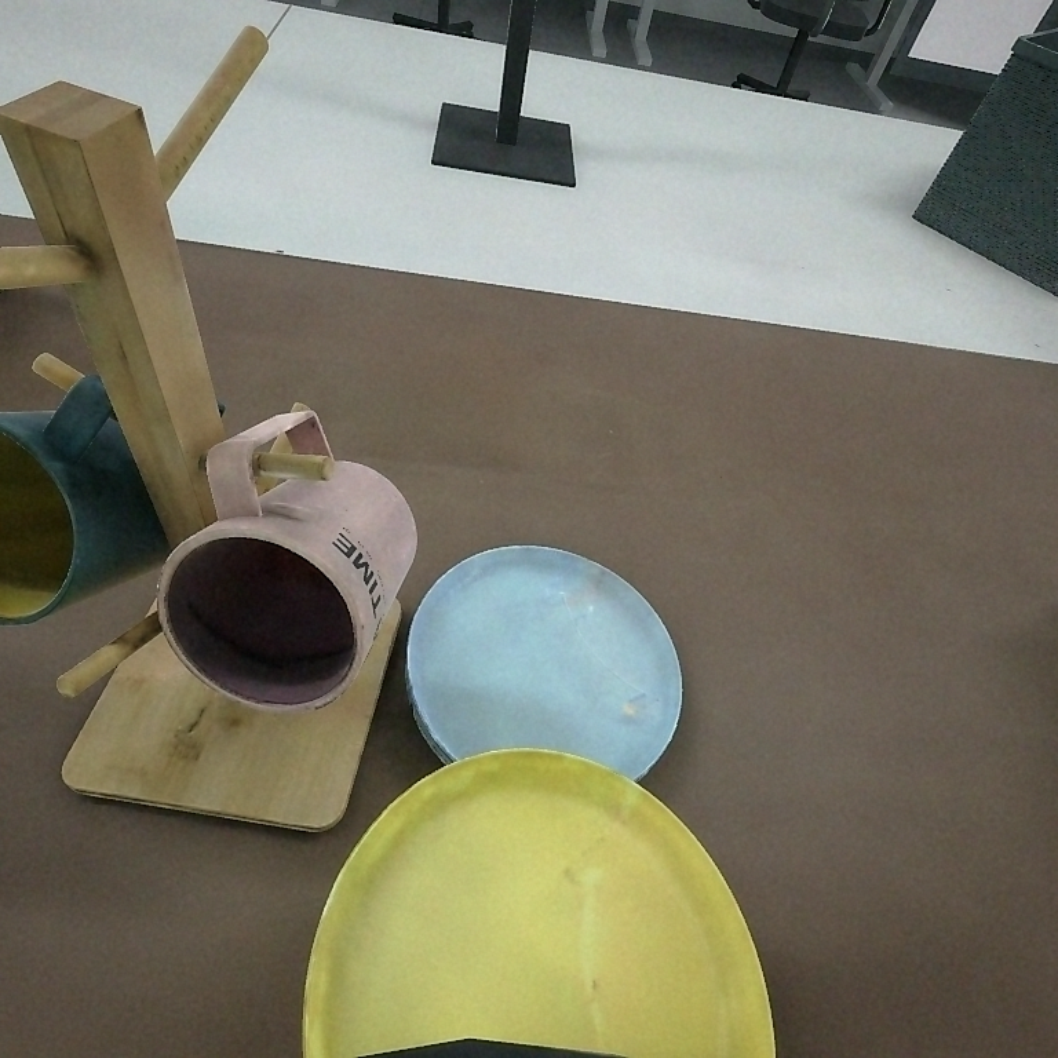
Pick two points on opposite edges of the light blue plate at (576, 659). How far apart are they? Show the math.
True span ≈ 18.5 cm
Opposite edges: (407, 644), (680, 673)
Span in pixels = √((680 − 407)² + (673 − 644)²) = 275 px
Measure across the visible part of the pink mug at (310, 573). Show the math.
True span ≈ 7.9 cm
Opposite edges: (209, 525), (388, 610)
Span in pixels = √((388 − 209)² + (610 − 525)²) = 198 px
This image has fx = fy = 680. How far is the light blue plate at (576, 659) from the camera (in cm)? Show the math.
Depth = focal length × true span / span in pixels = 680 × 18.5 / 275 = 45.7 cm
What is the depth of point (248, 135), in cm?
88.5
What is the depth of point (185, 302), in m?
0.226
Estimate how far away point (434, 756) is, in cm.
42.3
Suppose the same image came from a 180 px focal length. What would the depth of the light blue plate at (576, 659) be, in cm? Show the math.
Depth = focal length × true span / span in pixels = 180 × 18.5 / 275 = 12.1 cm
